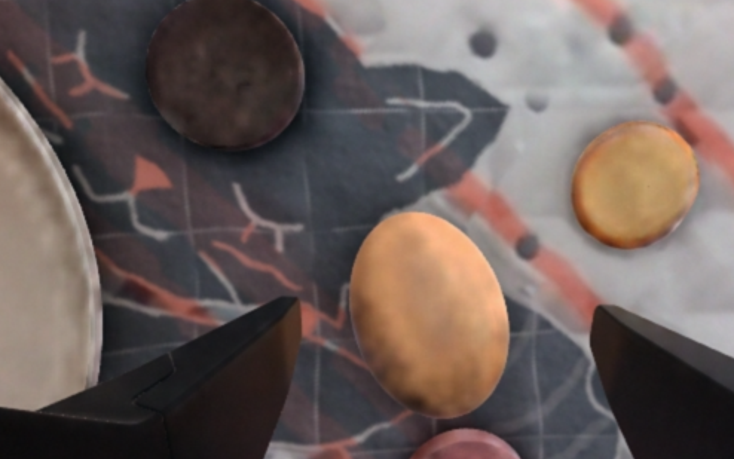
Can you tell me whether the brown egg at (447, 340) or pixel (728, 410) is closer to the camera?
Answer:
Pixel (728, 410).
Is the distance from the camera to pixel (288, 124) smaller than the distance from the camera to pixel (667, 424)? Write 1 for yes and 0 for no.
Answer:
0
From where the camera sits, does pixel (407, 391) lie nearer than the dark brown round cookie at (223, 72)? Write 1 for yes and 0 for no.
Answer:
1
Is pixel (471, 329) more in the foreground than the plain yellow round cookie at (645, 165)? Write 1 for yes and 0 for no.
Answer:
1
Need depth of pixel (703, 444) from the camera.
Answer:
Roughly 0.069 m.
